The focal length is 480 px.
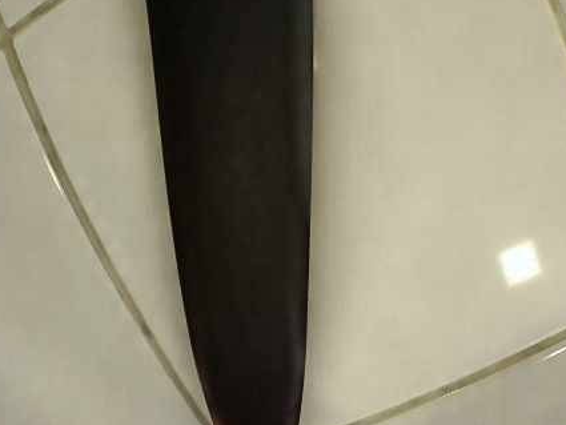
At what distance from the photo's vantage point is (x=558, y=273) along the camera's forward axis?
90 millimetres

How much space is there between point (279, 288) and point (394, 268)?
0.92 inches

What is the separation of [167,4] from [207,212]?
3.7 centimetres

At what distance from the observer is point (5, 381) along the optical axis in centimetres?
10.5

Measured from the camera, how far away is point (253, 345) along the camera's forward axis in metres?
0.089

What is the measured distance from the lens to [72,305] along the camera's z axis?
0.099m

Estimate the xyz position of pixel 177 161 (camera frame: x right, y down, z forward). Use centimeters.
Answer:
(-1.9, -0.9, 8.4)

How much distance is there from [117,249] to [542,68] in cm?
9.2

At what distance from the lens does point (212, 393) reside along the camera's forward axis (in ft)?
0.308

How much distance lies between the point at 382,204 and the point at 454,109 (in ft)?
0.074

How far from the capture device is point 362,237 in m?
0.091

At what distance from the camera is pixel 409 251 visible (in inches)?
3.59

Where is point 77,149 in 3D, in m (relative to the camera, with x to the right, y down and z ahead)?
(-0.041, -0.013, 0.091)

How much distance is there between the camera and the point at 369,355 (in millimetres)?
96
